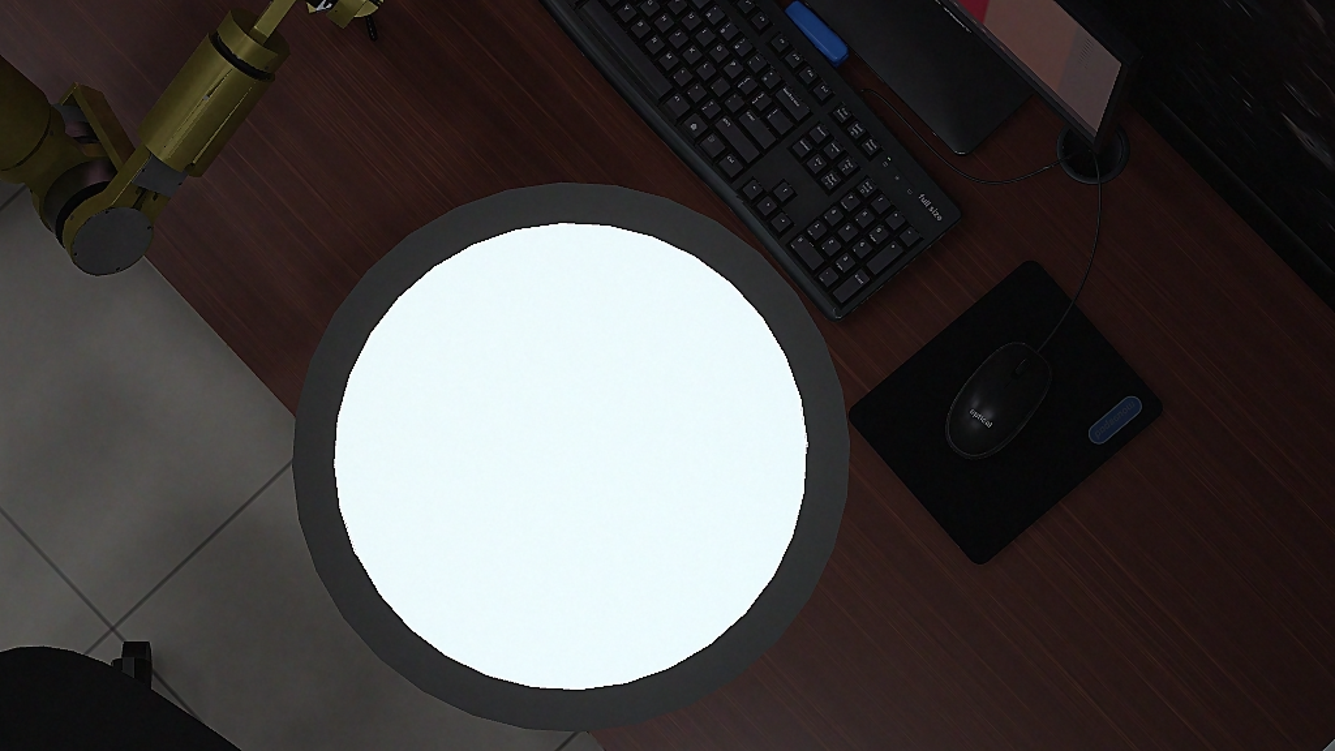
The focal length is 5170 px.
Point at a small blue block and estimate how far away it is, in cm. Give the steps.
Position in the image: (840, 50)
Edges: (789, 5), (844, 60)
Size in pixels = sqrt((844 - 789)^2 + (60 - 5)^2) = 78 px
Actual size ≈ 6.9 cm
Depth = focal length * actual size / size in pixels = 5170 * 6.9 / 78 = 457.3 cm
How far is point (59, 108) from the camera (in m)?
4.330
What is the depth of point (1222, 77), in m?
4.430
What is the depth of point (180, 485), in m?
5.233
